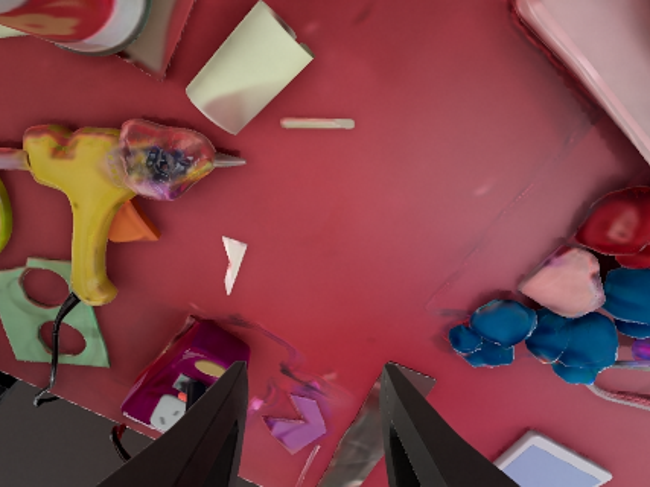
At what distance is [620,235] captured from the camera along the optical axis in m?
0.233

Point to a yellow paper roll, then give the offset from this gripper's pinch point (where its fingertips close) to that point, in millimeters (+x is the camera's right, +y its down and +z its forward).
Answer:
[236,70], offset (-38, -119, 65)

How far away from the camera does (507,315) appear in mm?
259

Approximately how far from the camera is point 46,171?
0.679ft

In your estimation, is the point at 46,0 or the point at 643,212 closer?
the point at 46,0

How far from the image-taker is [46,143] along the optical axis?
0.669 feet

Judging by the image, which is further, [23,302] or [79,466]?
[79,466]

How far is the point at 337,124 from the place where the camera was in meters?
0.216

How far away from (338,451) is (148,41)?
0.350 meters

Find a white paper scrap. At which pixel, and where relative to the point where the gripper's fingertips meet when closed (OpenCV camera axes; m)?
(233,268), offset (-0.061, -0.021, 0.151)

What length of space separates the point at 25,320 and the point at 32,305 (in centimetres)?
1.7

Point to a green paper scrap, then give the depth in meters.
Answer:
(22,314), 0.270 meters

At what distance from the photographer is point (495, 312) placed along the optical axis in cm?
26.3

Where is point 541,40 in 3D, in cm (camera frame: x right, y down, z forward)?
(11.2, -10.6, 19.8)

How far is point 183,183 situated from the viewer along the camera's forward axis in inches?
8.50

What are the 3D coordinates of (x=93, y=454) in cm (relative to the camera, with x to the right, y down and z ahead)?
(-94.4, 85.8, 148.2)

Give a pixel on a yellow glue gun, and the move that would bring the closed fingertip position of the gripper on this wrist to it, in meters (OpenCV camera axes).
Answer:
(154,159), offset (-0.093, -0.086, 0.099)

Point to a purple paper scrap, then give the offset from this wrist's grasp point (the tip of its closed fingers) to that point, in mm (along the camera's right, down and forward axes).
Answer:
(289, 434), offset (-29, 132, 224)

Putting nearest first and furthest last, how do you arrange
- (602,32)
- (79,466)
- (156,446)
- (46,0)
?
(156,446), (46,0), (602,32), (79,466)

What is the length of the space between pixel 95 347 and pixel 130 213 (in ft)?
0.423

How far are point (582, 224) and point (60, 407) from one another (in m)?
1.728

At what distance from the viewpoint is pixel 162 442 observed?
6.5 centimetres
